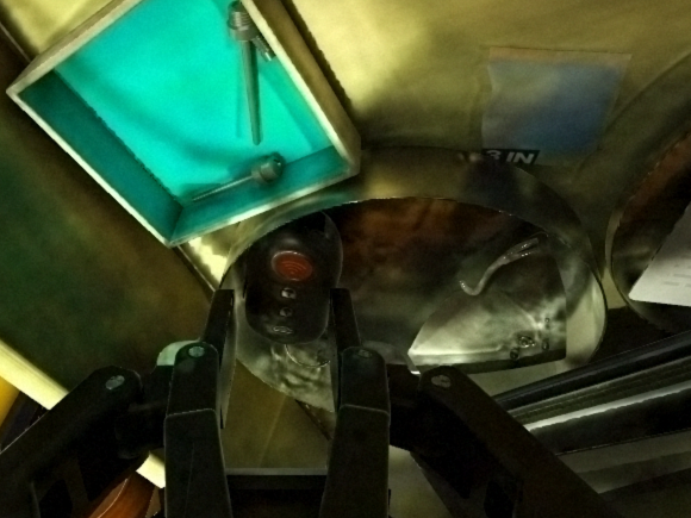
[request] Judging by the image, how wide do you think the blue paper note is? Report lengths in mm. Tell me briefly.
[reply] About 32 mm, judging by the image.
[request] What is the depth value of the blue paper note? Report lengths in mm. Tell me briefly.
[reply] Roughly 141 mm.
